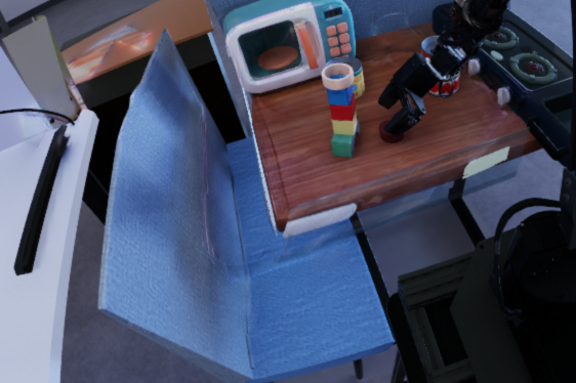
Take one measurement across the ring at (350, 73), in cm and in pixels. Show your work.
True span ≈ 4.1 cm
Opposite edges: (322, 76), (353, 76)
Apparent span = 353 − 322 = 31 px
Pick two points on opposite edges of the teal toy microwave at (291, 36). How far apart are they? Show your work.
True span ≈ 22.9 cm
Opposite edges: (228, 56), (352, 18)
Apparent span = √((352 − 228)² + (56 − 18)²) = 130 px
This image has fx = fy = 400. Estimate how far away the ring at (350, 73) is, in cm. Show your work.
Distance from the camera = focal length × true span ÷ apparent span = 400 × 4.1 ÷ 31 = 52.9 cm
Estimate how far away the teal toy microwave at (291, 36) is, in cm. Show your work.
Distance from the camera = focal length × true span ÷ apparent span = 400 × 22.9 ÷ 130 = 70.5 cm
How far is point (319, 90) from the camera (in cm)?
71.8
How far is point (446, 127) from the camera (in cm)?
58.2
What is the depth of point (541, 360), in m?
0.266
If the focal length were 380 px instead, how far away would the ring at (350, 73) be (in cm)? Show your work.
Distance from the camera = focal length × true span ÷ apparent span = 380 × 4.1 ÷ 31 = 50.3 cm
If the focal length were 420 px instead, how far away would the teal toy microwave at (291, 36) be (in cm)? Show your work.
Distance from the camera = focal length × true span ÷ apparent span = 420 × 22.9 ÷ 130 = 74.0 cm
